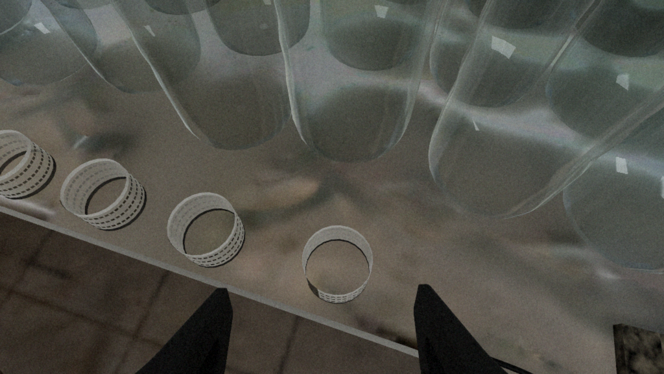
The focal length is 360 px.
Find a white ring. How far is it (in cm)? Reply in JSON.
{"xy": [321, 234], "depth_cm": 17.4}
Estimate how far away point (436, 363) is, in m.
0.101
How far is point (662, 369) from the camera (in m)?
0.153
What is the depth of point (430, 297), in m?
0.102
